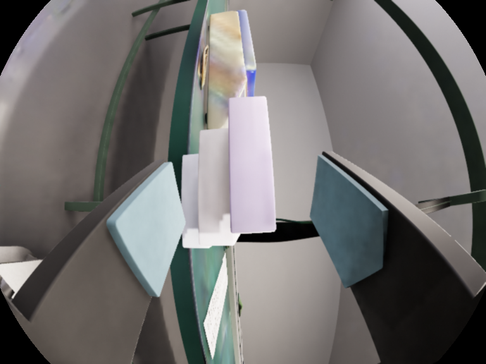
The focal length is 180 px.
the white paper sheet seen at (209,322) ahead of fingertips along the tool axis	54 millimetres
gripper line to the white paper sheet seen at (209,322), vertical (wrist cam)	down: 276 millimetres
horizontal and vertical end effector correction for the blue scale platform seen at (250,64)	right: 18 millimetres and up: 115 millimetres
fingertip move to the tan rubber bands seen at (203,72)	left: 67 millimetres, up: 90 millimetres and forward: 271 millimetres
jaw tip to the pack seen at (245,112) distance	85 millimetres
jaw tip to the spot at pixel (198,119) distance	247 millimetres
the spot at pixel (232,93) from gripper fingertips	295 millimetres
the white paper sheet seen at (209,322) left-right relation to gripper	left
